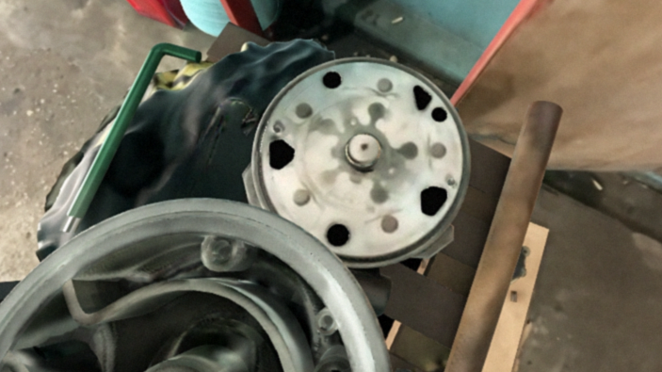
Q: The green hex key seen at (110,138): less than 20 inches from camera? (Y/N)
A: Y
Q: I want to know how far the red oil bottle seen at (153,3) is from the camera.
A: 34.5 inches
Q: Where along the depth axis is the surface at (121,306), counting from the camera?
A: 3.9 inches
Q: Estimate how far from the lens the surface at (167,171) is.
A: 9.9 inches
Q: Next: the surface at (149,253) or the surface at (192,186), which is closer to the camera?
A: the surface at (149,253)
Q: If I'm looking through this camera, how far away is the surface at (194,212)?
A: 4.1 inches
